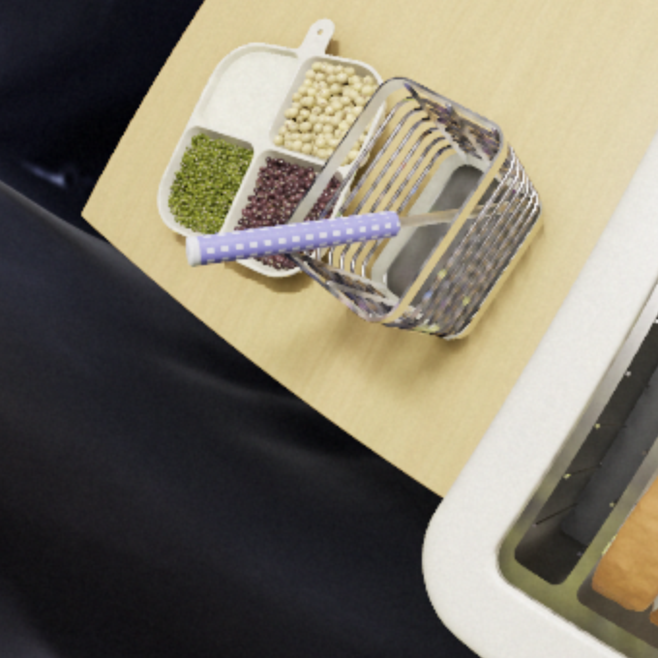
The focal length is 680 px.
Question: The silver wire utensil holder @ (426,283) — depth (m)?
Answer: The depth is 0.40 m.

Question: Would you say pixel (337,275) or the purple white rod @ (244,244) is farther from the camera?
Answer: Pixel (337,275) is further.

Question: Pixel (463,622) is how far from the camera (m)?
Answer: About 0.19 m.

